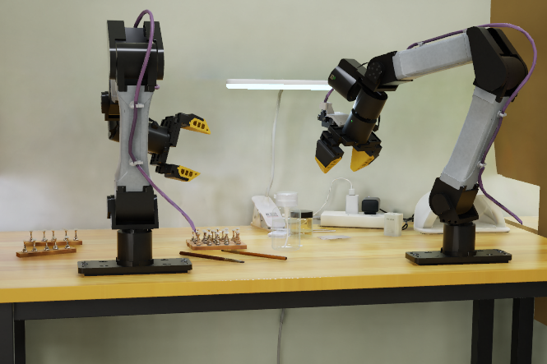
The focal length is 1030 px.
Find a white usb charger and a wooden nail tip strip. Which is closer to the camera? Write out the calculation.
White usb charger: pixel (351, 195), depth ~ 240.4 cm
Wooden nail tip strip: pixel (36, 252), depth ~ 196.8 cm
Depths: 196.8 < 240.4
Answer: wooden nail tip strip
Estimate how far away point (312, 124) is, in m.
2.43
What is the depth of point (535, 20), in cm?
234.4
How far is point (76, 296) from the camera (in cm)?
172.0
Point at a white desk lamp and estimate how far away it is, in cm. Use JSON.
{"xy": [261, 207], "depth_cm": 234.8}
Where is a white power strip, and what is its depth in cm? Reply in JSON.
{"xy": [339, 219], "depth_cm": 237.9}
